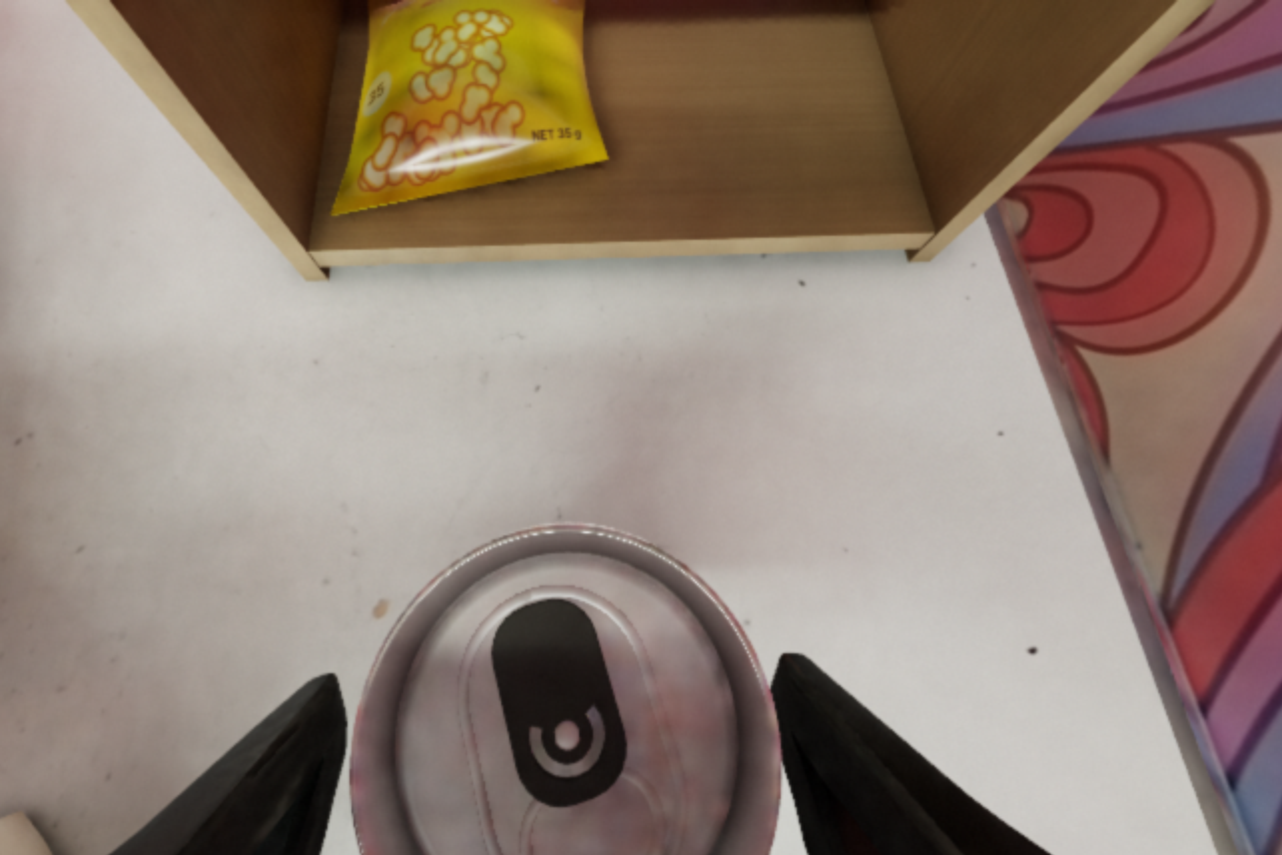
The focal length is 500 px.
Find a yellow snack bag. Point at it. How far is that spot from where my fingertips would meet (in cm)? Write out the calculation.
Where the fingertips would meet: at (560, 687), depth ≈ 9.4 cm
Yellow snack bag: at (476, 104), depth ≈ 22.2 cm
Ahead = object depth - fingertip depth = 22.2 - 9.4 = 12.8 cm
Right of the fingertips ≈ -4.2 cm
Down from the fingertips ≈ -19.4 cm
Straight-line distance = √(ahead² + right² + down²) = √(12.8² + (-4.2)² + (-19.4)²) = 23.6 cm
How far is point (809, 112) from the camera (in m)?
0.260
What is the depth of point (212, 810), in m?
0.060
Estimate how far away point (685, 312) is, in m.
0.248
